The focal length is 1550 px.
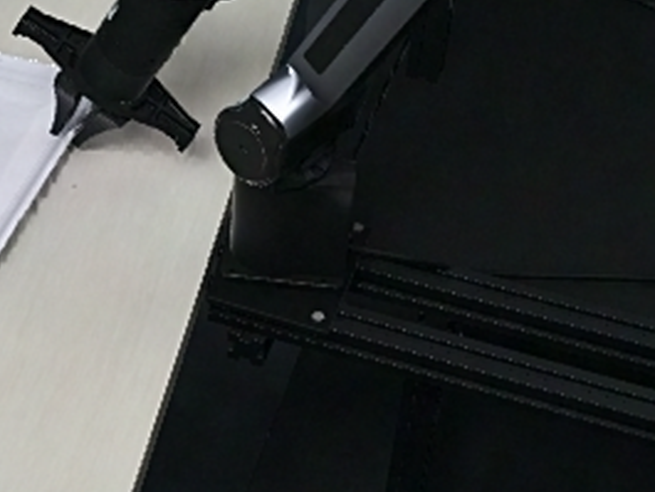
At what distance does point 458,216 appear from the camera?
1.311 m

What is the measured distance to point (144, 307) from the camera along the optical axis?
1.147 meters

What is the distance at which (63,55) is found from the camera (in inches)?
47.03

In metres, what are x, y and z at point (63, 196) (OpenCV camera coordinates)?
(-0.212, -0.040, 1.228)

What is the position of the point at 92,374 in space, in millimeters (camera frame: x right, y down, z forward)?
(-168, 92, 1097)

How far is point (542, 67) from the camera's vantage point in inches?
57.65

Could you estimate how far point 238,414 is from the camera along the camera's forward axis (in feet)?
6.671

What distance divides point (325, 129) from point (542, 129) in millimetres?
338

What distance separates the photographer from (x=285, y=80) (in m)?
1.070

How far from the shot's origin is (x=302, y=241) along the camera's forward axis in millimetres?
1161

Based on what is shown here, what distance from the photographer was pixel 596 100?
56.51 inches

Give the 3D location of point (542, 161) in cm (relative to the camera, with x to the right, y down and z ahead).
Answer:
(18.5, -7.2, 136.9)

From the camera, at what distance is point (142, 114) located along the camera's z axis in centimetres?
119.9
